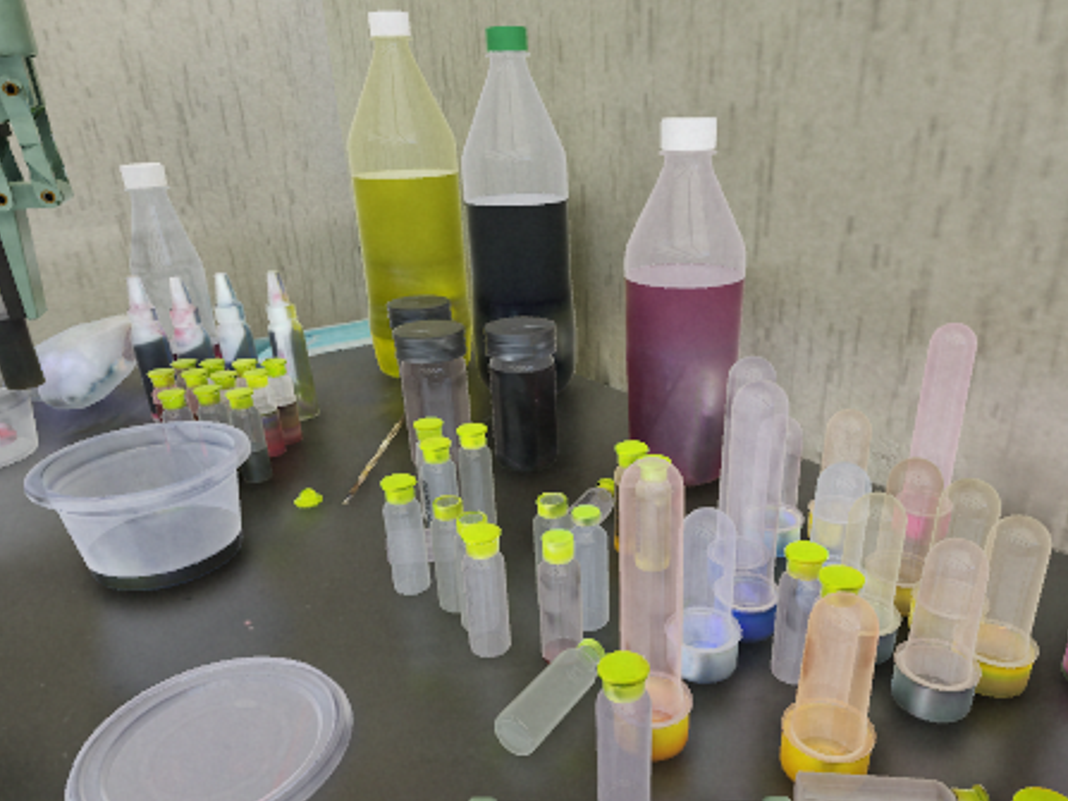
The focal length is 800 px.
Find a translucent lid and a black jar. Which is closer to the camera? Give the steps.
Translucent lid: pixel (180, 790), depth: about 28.9 cm
Black jar: pixel (526, 412), depth: about 50.6 cm
Depths: 28.9 < 50.6
Closer: translucent lid
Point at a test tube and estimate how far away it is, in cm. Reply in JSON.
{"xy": [643, 625], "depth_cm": 27.2}
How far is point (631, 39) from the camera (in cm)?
55.1
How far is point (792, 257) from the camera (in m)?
0.504
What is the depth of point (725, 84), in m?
0.504
